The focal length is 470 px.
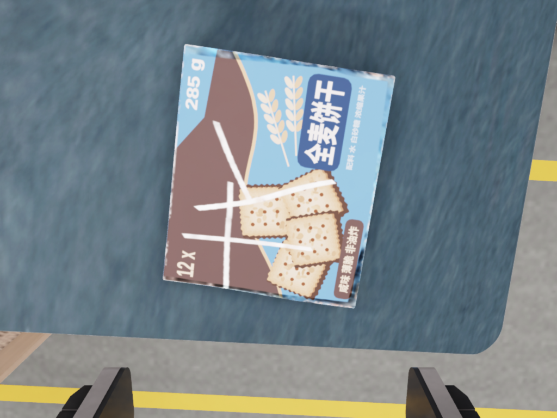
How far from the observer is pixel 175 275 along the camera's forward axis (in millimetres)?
343

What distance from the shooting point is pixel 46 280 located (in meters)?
0.397

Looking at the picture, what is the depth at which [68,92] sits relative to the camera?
363 millimetres

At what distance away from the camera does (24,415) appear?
1.247 meters

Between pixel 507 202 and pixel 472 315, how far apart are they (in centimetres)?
10.2

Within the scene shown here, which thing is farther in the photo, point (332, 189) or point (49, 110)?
point (49, 110)

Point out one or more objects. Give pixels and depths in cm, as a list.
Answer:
- blue snack box [234, 202]: 33.1 cm

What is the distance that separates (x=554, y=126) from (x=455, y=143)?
2.869 ft

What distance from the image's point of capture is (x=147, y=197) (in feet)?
1.251

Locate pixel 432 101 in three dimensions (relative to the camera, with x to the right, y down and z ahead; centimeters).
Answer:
(11.9, -8.3, 36.5)

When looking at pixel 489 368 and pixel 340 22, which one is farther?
pixel 489 368

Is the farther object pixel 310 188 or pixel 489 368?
pixel 489 368

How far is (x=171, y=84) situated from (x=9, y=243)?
190 mm

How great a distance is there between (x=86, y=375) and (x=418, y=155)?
1.148 m

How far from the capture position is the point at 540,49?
1.169ft

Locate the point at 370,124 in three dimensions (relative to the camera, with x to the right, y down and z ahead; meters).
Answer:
(0.063, -0.057, 0.319)

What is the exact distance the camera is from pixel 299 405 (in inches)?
48.87

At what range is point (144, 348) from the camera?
47.39 inches
